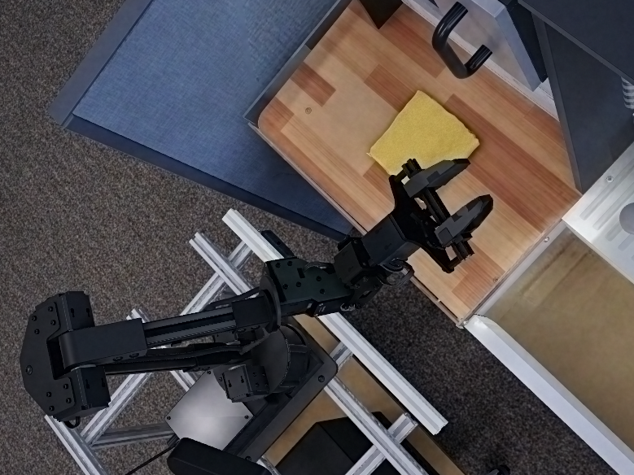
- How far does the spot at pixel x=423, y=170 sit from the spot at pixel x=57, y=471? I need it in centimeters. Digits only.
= 141
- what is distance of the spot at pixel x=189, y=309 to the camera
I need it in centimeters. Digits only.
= 113
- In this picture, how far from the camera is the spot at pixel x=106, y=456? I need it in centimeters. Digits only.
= 174
